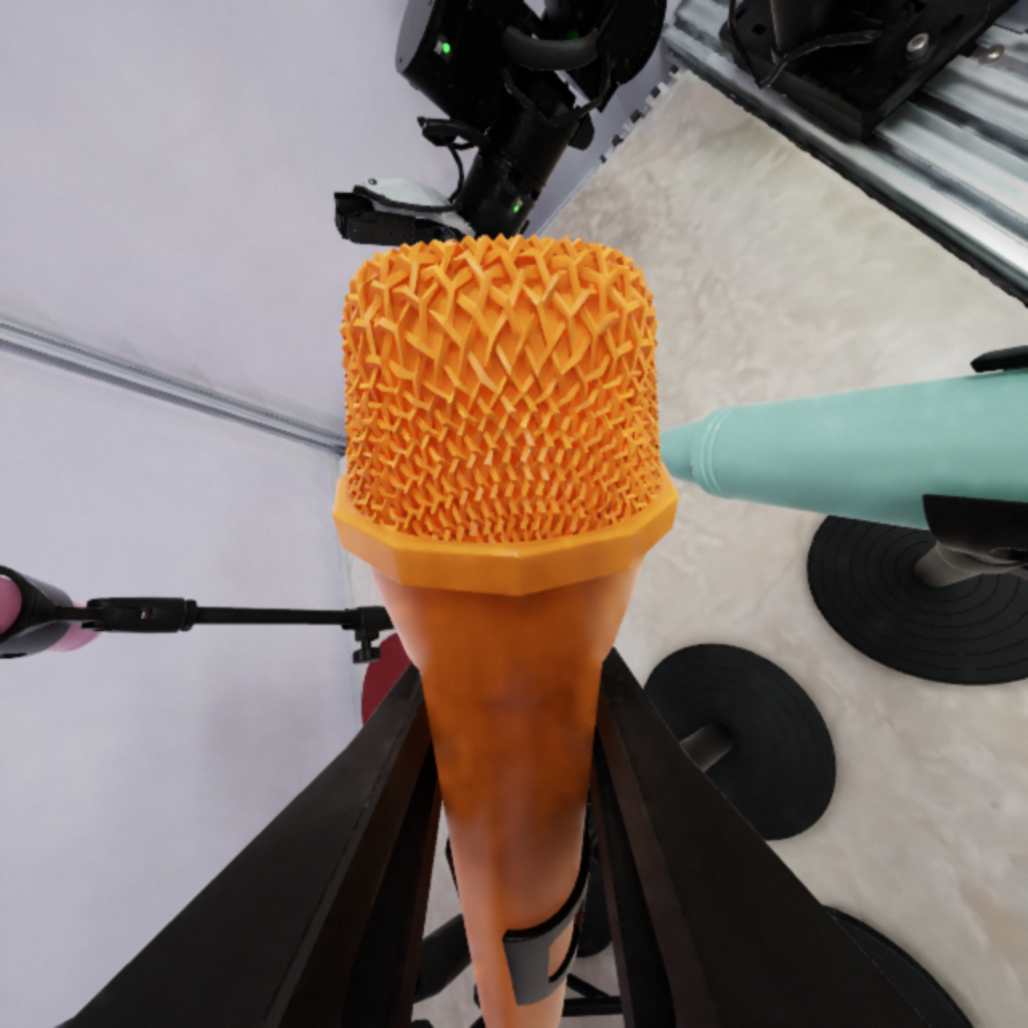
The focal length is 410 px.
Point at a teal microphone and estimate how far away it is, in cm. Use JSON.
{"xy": [866, 439], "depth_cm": 8.4}
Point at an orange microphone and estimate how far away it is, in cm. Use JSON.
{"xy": [487, 554], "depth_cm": 4.1}
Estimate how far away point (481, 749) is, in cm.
6.6
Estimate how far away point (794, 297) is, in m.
0.31
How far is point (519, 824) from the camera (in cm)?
7.4
